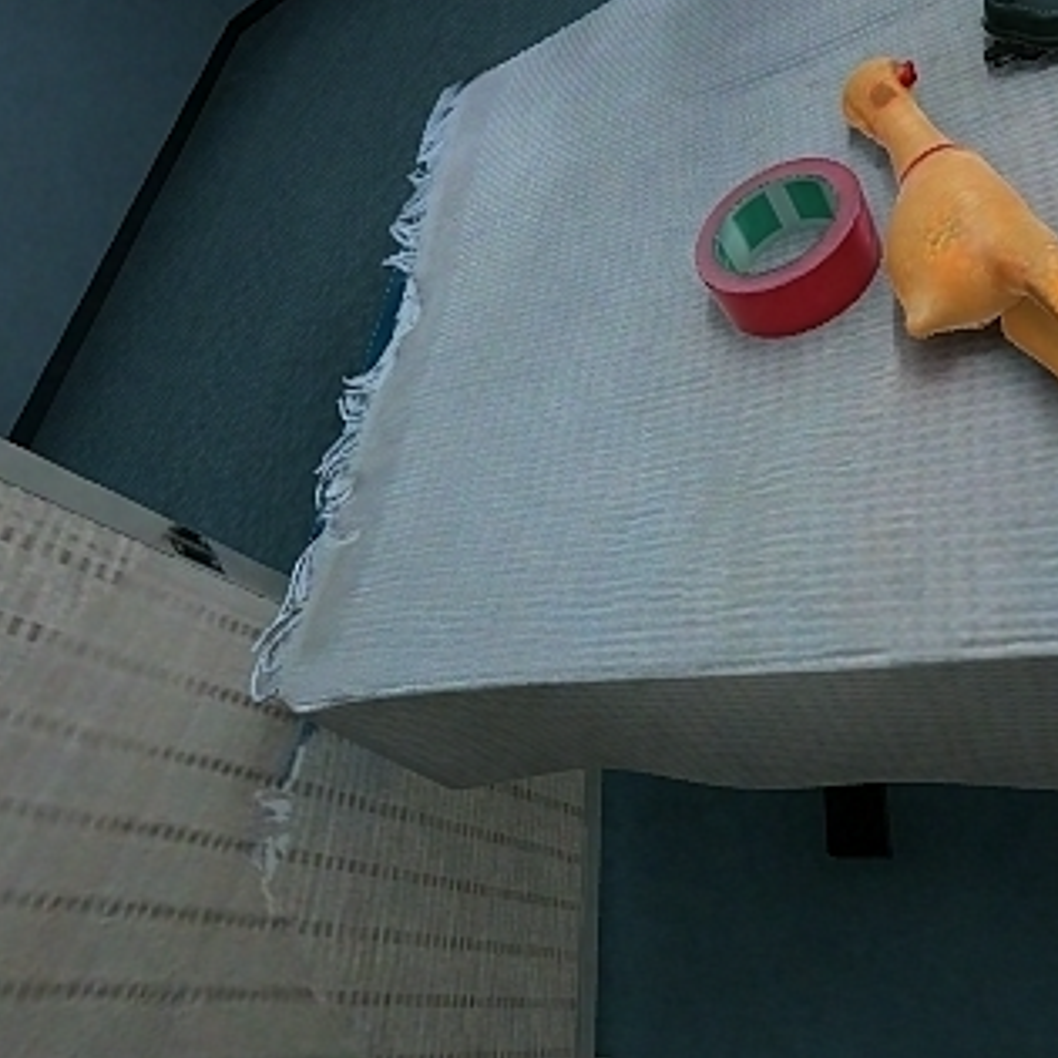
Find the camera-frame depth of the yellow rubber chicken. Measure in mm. 391 mm
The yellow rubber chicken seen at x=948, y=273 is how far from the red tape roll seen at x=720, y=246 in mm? 163 mm
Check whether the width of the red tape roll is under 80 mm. no
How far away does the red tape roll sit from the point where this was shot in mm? 521 mm
